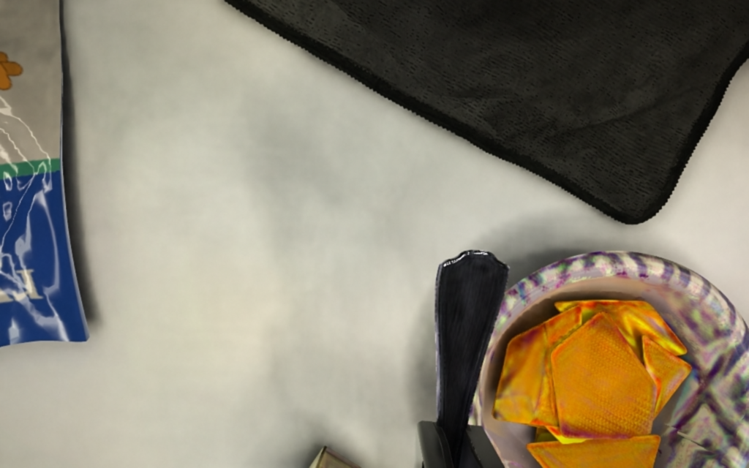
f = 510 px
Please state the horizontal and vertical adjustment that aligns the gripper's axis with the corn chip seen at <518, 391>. Right by 5.1 centimeters, then down by 1.6 centimeters.
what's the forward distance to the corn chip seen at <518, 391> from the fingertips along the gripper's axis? 9.7 centimeters.
